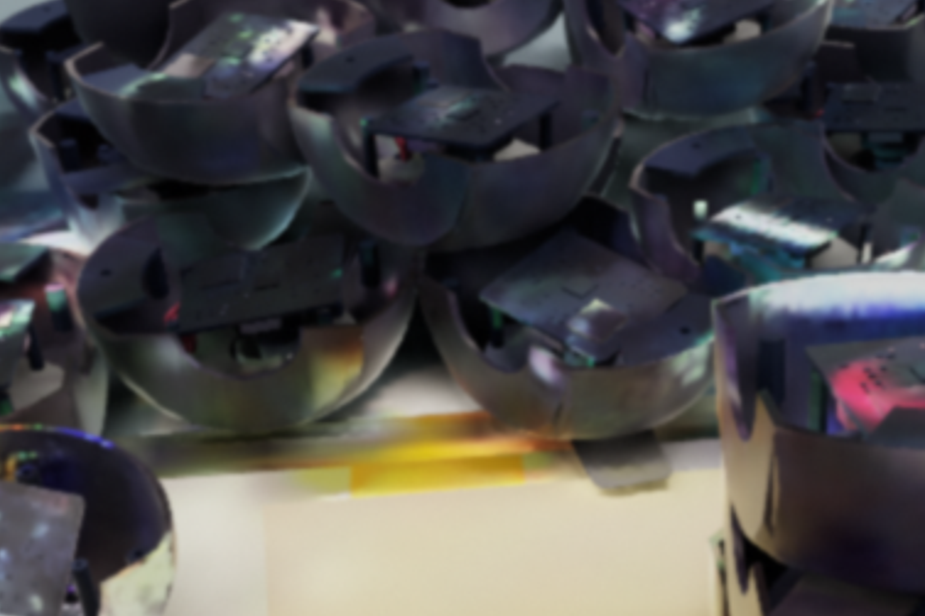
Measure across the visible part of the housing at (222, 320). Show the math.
True size ~ 9.4 cm
Edges: (86, 326), (411, 312)
Size in pixels = sqrt((411 - 86)**2 + (326 - 312)**2) = 325 px
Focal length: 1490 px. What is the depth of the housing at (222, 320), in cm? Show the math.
Distance = focal length * true size / size in pixels = 1490 * 9.4 / 325 = 43.1 cm
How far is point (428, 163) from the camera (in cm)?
43.7
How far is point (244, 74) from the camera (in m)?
0.499
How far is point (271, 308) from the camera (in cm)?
45.2
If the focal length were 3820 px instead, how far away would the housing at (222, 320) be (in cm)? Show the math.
Distance = focal length * true size / size in pixels = 3820 * 9.4 / 325 = 110.5 cm
